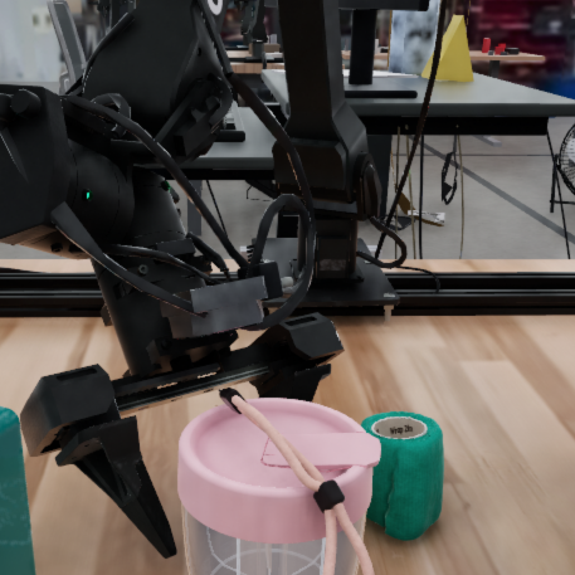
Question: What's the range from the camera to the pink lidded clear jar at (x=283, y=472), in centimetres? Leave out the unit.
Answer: 35.6

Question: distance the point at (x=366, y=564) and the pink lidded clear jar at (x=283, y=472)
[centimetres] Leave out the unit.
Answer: 5.9

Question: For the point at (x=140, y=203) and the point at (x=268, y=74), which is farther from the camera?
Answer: point at (x=268, y=74)

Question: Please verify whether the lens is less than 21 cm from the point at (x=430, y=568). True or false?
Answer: false

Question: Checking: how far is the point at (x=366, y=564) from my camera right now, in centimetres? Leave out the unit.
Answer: 31.5

